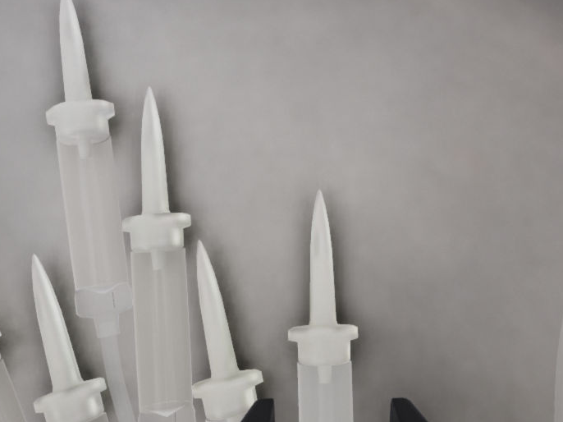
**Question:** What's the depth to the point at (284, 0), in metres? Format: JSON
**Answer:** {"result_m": 0.153}

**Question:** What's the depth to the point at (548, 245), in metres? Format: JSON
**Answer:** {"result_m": 0.143}

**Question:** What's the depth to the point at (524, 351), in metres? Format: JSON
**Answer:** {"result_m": 0.141}

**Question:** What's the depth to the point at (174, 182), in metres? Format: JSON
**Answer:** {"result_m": 0.150}

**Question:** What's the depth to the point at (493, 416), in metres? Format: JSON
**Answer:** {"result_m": 0.140}

